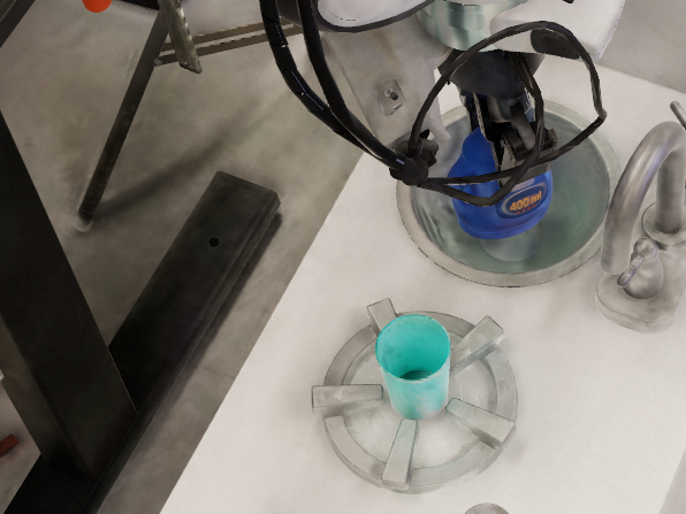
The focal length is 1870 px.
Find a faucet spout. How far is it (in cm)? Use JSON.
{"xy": [653, 152], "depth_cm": 117.3}
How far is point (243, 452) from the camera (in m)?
1.243
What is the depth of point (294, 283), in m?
1.314
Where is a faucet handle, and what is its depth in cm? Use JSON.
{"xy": [641, 281], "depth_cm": 127.1}
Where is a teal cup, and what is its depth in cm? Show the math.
Pixel: (426, 340)
Opposite edges: (379, 367), (450, 367)
Apparent size = 450 - 379 = 71 px
Actual size ≈ 4.5 cm
Depth = focal length × actual size / apparent size = 1870 × 4.5 / 71 = 118.5 cm
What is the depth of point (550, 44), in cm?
112.8
